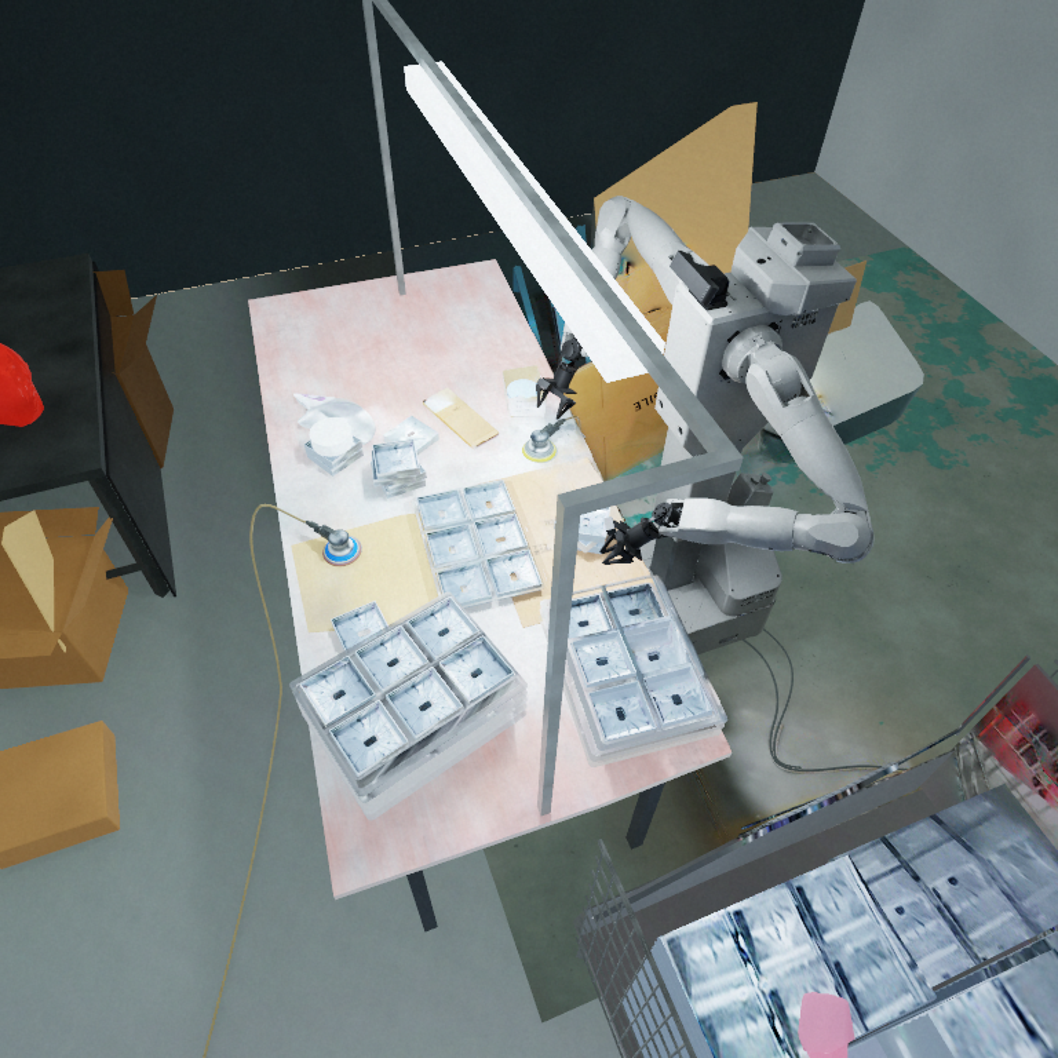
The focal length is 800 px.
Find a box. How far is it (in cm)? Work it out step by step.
Location: (613, 649)
Opposite edges: (577, 665), (628, 652)
Span in the image = sqrt((628 - 577)**2 + (665 - 652)**2) = 53 px
Physical span ~ 14.3 cm
Depth = focal length * physical span / span in the image = 800 * 14.3 / 53 = 215.8 cm
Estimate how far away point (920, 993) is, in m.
1.567
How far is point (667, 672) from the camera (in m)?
2.021
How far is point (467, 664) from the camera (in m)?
1.974
